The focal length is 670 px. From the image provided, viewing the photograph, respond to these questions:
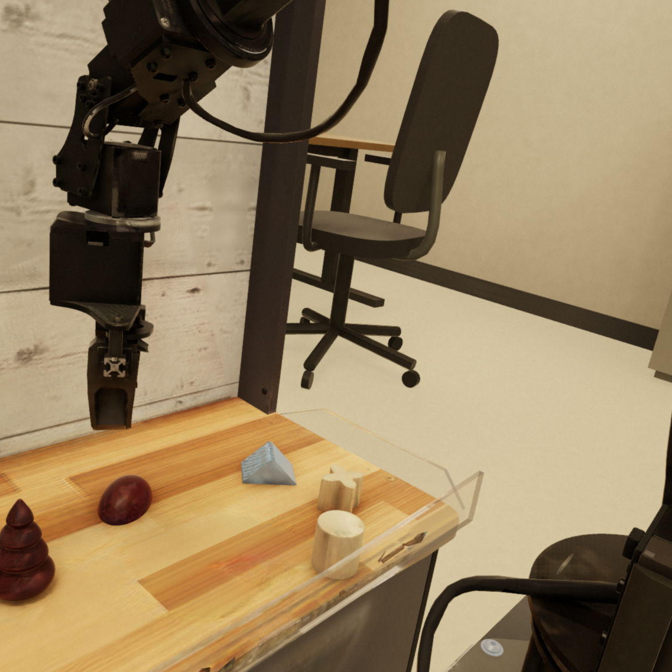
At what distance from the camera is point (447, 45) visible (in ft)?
5.858

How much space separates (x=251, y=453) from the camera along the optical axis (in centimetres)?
52.4

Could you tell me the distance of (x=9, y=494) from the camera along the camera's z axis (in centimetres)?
42.6

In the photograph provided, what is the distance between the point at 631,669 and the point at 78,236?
0.301 metres

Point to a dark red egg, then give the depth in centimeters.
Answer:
(126, 502), 41.7 centimeters

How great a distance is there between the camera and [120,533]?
0.404 meters

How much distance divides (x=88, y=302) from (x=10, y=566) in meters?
0.140

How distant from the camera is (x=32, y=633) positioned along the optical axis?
1.051ft

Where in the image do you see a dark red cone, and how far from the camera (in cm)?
(23, 548), 33.4 cm

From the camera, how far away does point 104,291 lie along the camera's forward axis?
353 millimetres

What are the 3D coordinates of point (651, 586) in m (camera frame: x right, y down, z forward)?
(0.080, 0.064, 0.172)

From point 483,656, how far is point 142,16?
320mm

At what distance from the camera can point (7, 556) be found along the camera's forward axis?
33.3 centimetres

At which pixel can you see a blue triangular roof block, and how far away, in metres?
(257,467), 0.481 metres

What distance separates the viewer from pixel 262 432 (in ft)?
1.838

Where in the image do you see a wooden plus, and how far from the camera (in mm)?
[335, 494], 458 mm

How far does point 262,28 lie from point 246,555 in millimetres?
290

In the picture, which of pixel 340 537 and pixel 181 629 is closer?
pixel 181 629

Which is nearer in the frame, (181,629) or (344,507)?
(181,629)

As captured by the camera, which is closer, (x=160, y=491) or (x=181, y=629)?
(x=181, y=629)

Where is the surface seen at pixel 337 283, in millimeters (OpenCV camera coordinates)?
(5, -177, 2265)
